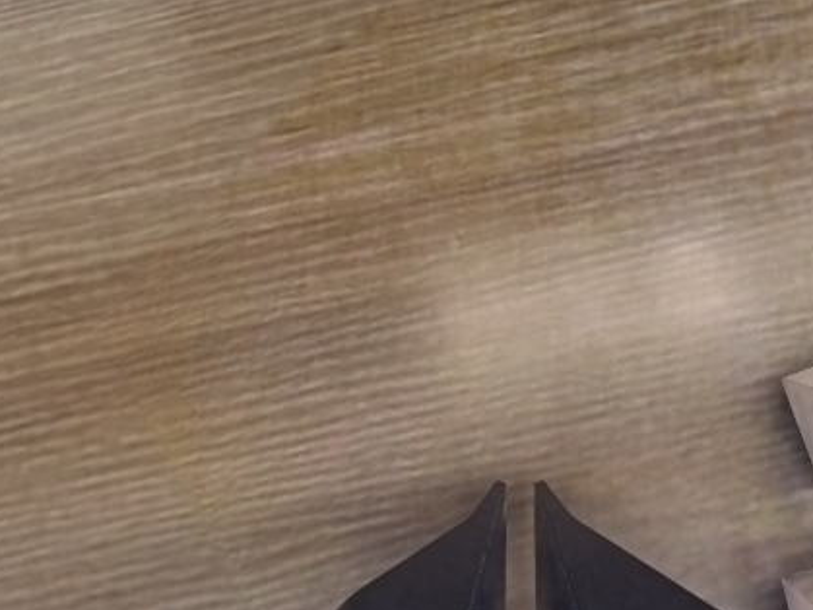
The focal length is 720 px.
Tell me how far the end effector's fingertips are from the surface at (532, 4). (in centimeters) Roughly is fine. around 13 cm
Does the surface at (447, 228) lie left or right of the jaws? left
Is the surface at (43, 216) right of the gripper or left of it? left
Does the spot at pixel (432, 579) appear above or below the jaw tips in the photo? below
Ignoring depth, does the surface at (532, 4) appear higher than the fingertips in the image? yes
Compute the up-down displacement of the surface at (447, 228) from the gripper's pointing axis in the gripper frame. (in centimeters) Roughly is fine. up: 7 cm
